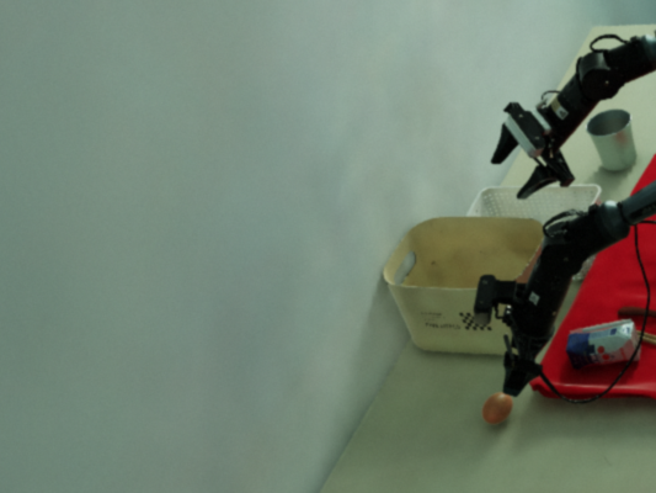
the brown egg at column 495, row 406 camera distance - 4.06 metres
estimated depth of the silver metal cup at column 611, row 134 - 4.48 metres
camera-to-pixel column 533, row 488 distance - 3.94 metres
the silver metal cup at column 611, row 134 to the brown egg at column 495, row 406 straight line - 0.63 metres
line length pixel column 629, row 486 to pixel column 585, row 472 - 0.08 metres
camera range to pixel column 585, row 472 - 3.93 metres
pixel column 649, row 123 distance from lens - 4.62 metres
